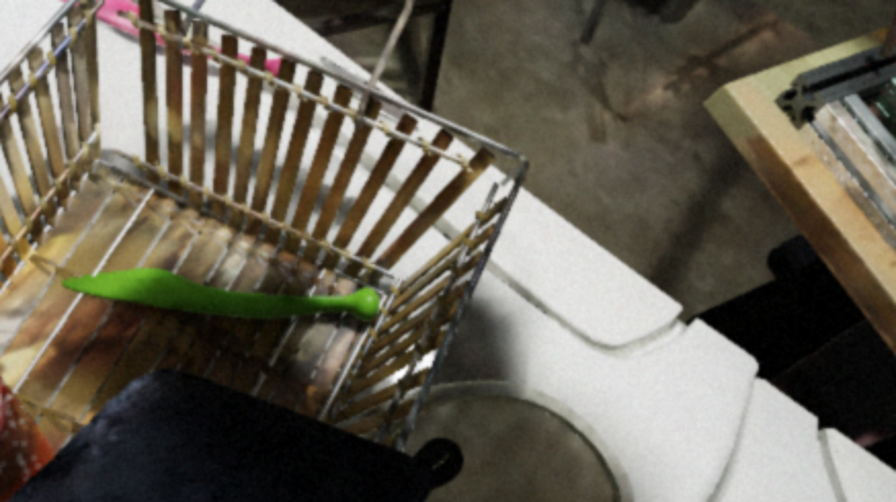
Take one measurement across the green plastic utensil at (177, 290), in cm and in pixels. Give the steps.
True size ≈ 17.5 cm
Endpoints: (61, 280), (379, 309)
Apparent size = √((379 - 61)² + (309 - 280)²) = 319 px
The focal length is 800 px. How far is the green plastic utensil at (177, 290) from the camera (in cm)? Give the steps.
Depth = focal length × true size / apparent size = 800 × 17.5 / 319 = 43.9 cm
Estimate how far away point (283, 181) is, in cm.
44.3
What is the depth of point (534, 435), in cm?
43.2
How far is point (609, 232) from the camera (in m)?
1.652
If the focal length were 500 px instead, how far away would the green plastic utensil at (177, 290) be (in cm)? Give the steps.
Depth = focal length × true size / apparent size = 500 × 17.5 / 319 = 27.4 cm
